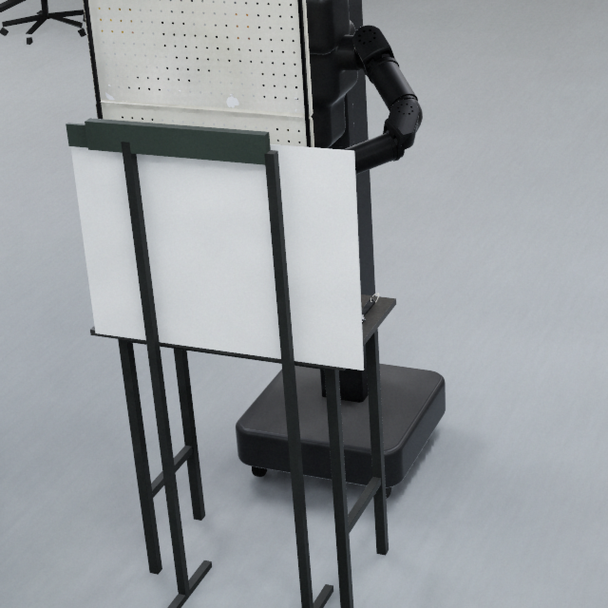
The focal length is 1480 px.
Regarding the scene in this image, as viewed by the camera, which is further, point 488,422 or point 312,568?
point 488,422

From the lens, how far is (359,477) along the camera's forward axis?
4.708 meters

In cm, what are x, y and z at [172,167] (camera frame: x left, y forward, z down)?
(33.5, 376.4, -34.7)

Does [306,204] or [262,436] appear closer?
[306,204]

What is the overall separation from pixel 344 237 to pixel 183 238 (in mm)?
454

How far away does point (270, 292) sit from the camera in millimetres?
3813

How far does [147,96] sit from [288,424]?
0.937m

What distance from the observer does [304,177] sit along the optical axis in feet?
11.894

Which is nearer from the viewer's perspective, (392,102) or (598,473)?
(392,102)

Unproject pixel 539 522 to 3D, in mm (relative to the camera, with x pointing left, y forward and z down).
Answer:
(-733, 4611, 683)

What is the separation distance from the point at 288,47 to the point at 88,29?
534 millimetres

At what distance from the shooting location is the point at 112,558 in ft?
15.067

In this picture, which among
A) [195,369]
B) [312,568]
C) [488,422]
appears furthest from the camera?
[195,369]

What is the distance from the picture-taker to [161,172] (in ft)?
12.410

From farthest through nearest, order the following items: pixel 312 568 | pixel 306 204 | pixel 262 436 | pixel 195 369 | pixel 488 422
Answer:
pixel 195 369 > pixel 488 422 > pixel 262 436 > pixel 312 568 > pixel 306 204

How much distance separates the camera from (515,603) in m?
4.259

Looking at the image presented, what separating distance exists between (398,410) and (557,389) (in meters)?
0.780

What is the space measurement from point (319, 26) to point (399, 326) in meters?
2.003

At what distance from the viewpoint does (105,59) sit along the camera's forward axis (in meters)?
3.757

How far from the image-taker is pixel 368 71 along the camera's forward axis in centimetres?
414.2

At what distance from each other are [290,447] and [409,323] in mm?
2008

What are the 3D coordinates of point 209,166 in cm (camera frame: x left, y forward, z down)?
(23.8, 371.9, -34.5)

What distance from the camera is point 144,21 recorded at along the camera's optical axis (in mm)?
3666
